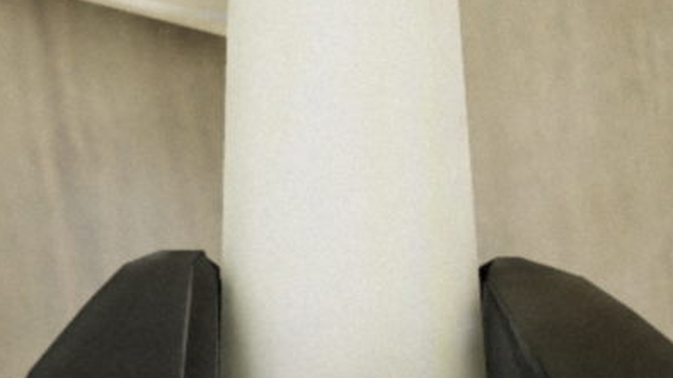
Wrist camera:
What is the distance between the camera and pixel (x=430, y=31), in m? 0.154 metres
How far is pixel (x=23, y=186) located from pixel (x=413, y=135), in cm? 11.3 centimetres
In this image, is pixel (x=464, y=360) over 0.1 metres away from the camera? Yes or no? yes
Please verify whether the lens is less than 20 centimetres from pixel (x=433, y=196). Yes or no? yes
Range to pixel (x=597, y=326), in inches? 5.1 inches
